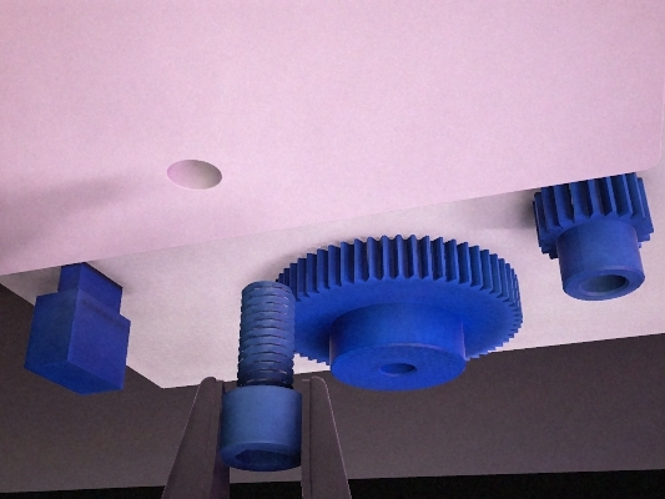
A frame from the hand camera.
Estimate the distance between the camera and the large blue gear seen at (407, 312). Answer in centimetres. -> 19.0
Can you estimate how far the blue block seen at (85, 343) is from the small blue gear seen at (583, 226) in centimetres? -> 11.1
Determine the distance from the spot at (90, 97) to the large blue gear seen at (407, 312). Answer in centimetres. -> 9.6
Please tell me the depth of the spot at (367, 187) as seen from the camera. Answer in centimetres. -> 14.0
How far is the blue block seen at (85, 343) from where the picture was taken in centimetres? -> 18.5
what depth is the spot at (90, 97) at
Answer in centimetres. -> 11.8
